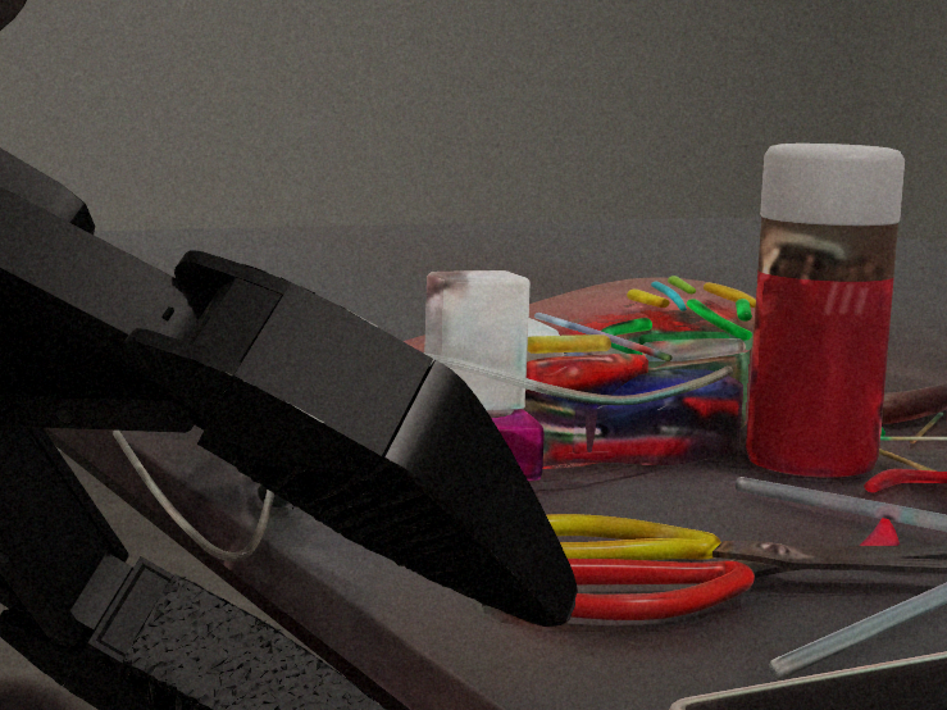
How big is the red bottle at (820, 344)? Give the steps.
Physical size ≈ 12.3 cm
Edge pixels: (812, 476), (829, 225)
Apparent size = √((829 − 812)² + (476 − 225)²) = 252 px
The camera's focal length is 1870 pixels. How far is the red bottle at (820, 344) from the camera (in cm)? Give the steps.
Depth = focal length × physical size / apparent size = 1870 × 12.3 / 252 = 91.3 cm
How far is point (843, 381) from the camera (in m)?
0.91
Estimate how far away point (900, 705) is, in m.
0.55
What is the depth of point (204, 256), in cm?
34.8
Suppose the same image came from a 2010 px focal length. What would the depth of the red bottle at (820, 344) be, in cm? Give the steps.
Depth = focal length × physical size / apparent size = 2010 × 12.3 / 252 = 98.1 cm
